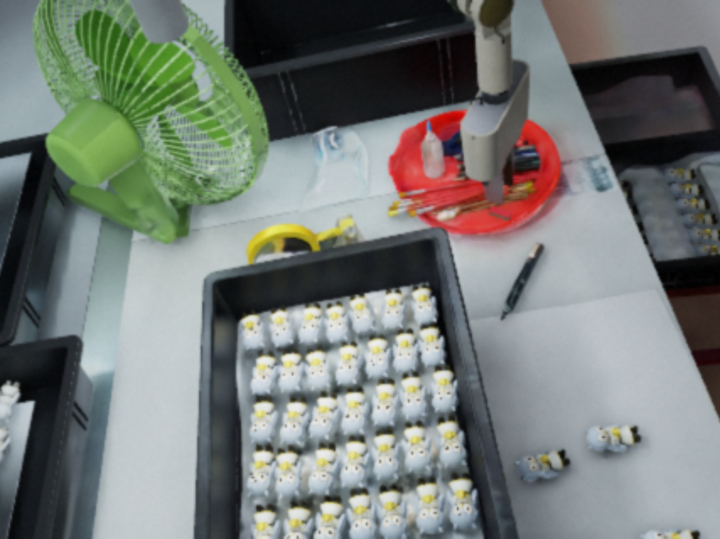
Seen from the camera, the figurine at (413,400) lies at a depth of 89 centimeters.
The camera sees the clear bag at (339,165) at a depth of 130 centimeters.
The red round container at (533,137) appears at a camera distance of 126 centimeters.
